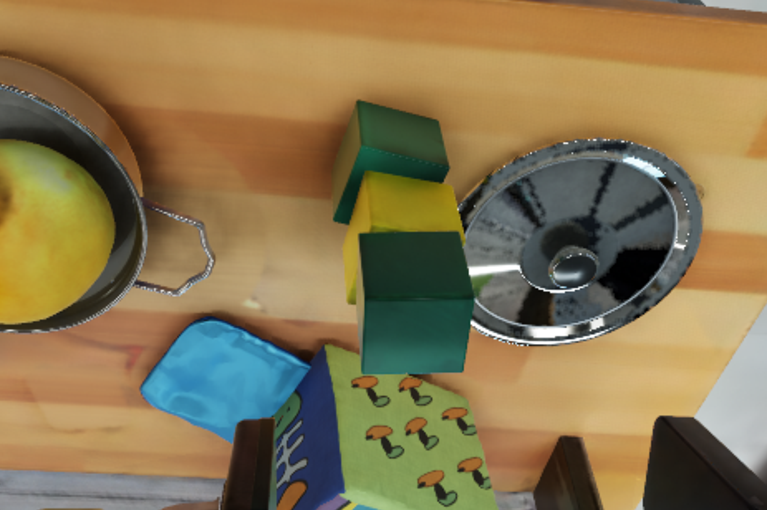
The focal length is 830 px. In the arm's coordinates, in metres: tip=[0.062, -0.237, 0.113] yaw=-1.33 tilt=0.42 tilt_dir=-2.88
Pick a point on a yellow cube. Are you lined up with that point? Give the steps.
Yellow cube: pixel (429, 209)
Spot straight below the gripper: (394, 94)
Gap right in the image ≈ 0.007 m
Gap up in the image ≈ -0.013 m
Image right, in the arm's axes = (cos(yaw), sin(yaw)) = (cos(-1.33), sin(-1.33)) = (0.238, -0.971)
Image up, in the arm's axes = (-sin(yaw), cos(yaw)) = (0.971, 0.238)
Move = gap right * image right + gap up * image up = 0.007 * (0.238, -0.971) + (-0.013) * (0.971, 0.238) = (-0.011, -0.010) m
Goal = tip + move = (0.062, -0.237) + (-0.011, -0.010) = (0.051, -0.247) m
Distance to move = sqrt((-0.011)^2 + (-0.010)^2) = 0.015 m
Lined up (within 0.02 m)? 0.015 < 0.02, so yes
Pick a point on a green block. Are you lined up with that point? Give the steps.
Green block: pixel (396, 312)
Spot straight below the gripper: (394, 94)
Gap right in the image ≈ -0.006 m
Gap up in the image ≈ -0.016 m
Image right, in the arm's axes = (cos(yaw), sin(yaw)) = (cos(-1.33), sin(-1.33)) = (0.238, -0.971)
Image up, in the arm's axes = (-sin(yaw), cos(yaw)) = (0.971, 0.238)
Move = gap right * image right + gap up * image up = -0.006 * (0.238, -0.971) + (-0.016) * (0.971, 0.238) = (-0.017, 0.002) m
Goal = tip + move = (0.062, -0.237) + (-0.017, 0.002) = (0.045, -0.235) m
Distance to move = sqrt((-0.017)^2 + 0.002^2) = 0.017 m
Lined up (within 0.02 m)? 0.017 < 0.02, so yes
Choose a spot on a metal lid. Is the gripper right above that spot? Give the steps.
Metal lid: pixel (542, 239)
Spot straight below the gripper: (394, 94)
Gap right in the image ≈ 0.059 m
Gap up in the image ≈ -0.057 m
Image right, in the arm's axes = (cos(yaw), sin(yaw)) = (cos(-1.33), sin(-1.33)) = (0.238, -0.971)
Image up, in the arm's axes = (-sin(yaw), cos(yaw)) = (0.971, 0.238)
Move = gap right * image right + gap up * image up = 0.059 * (0.238, -0.971) + (-0.057) * (0.971, 0.238) = (-0.041, -0.071) m
Goal = tip + move = (0.062, -0.237) + (-0.041, -0.071) = (0.021, -0.308) m
Distance to move = sqrt((-0.041)^2 + (-0.071)^2) = 0.082 m
Lined up (within 0.02 m)? 0.082 >= 0.02, so no
